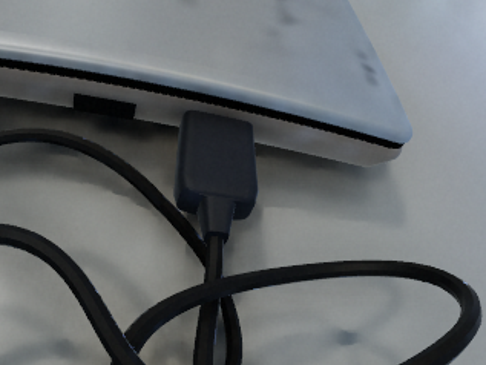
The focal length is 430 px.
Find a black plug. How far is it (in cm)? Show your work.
Location: (209, 184)
Edge pixels: (174, 175), (257, 181)
Size in pixels = sqrt((257 - 174)**2 + (181 - 175)**2) = 83 px
True size ~ 1.5 cm
Distance = focal length * true size / size in pixels = 430 * 1.5 / 83 = 7.8 cm
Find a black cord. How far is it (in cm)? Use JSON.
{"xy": [431, 362], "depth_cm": 3.9}
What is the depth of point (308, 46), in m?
0.103
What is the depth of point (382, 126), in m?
0.093
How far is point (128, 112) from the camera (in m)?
0.083
